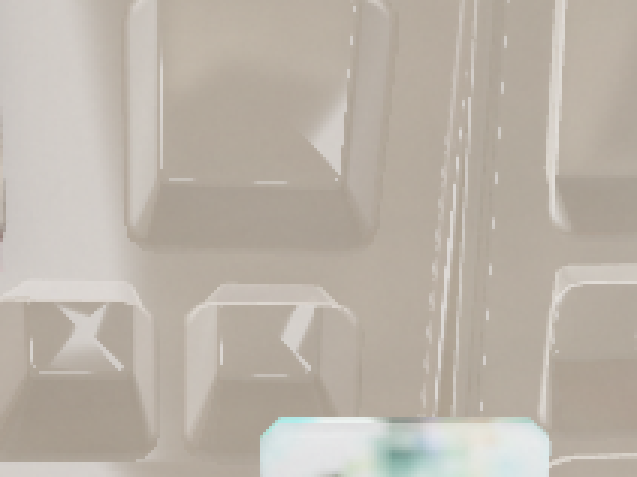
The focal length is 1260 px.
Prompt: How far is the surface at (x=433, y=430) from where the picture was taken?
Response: Roughly 88 millimeters.

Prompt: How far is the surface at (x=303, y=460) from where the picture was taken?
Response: Roughly 88 millimeters.

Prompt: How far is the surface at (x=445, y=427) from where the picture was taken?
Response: Roughly 88 millimeters.

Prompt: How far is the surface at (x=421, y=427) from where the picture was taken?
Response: Roughly 88 millimeters.

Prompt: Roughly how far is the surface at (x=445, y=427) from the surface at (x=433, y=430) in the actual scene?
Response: Roughly 1 millimeter.

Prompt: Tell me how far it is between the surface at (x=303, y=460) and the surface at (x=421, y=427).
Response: Roughly 9 millimeters.

